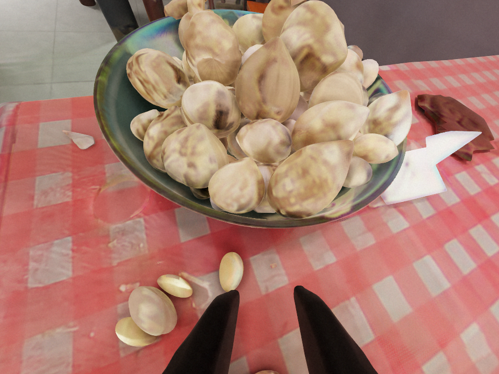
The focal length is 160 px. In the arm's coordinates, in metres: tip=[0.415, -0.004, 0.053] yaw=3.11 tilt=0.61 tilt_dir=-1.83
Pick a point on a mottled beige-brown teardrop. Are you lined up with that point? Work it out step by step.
Mottled beige-brown teardrop: pixel (297, 188)
Going straight down, the gripper lands at: (253, 280)
Gap right in the picture ~ 0.012 m
Gap up in the picture ~ 0.051 m
Picture right, in the arm's axes = (cos(yaw), sin(yaw)) = (cos(3.11), sin(3.11)) = (-1.000, 0.032)
Picture up, in the arm's axes = (-sin(yaw), cos(yaw)) = (-0.032, -1.000)
Move = gap right * picture right + gap up * picture up = 0.012 * (-1.000, 0.032) + 0.051 * (-0.032, -1.000) = (-0.014, -0.051) m
Target = tip + move = (0.415, -0.004) + (-0.014, -0.051) = (0.401, -0.055) m
Length of the move = sqrt((-0.014)**2 + (-0.051)**2) = 0.053 m
Lined up (within 0.02 m)? 0.053 >= 0.02, so no
